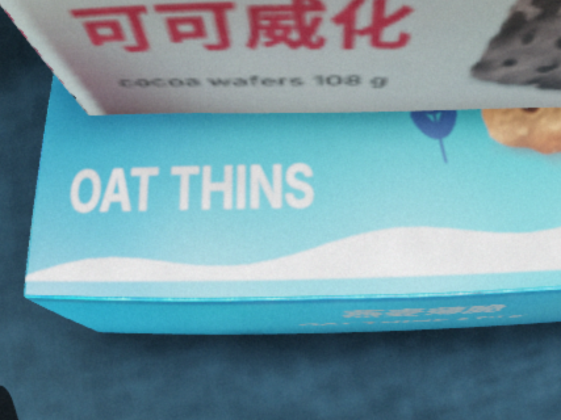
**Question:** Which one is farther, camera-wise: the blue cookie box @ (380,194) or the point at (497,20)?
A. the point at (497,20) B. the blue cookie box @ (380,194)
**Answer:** B

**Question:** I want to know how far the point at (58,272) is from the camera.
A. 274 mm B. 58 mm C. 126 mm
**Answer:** C

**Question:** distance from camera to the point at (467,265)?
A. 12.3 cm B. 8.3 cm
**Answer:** A

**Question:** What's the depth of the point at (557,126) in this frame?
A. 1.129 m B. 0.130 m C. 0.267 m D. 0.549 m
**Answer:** B

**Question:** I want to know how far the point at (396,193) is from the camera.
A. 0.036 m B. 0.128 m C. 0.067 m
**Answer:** B

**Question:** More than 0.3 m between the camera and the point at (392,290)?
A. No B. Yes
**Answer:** A

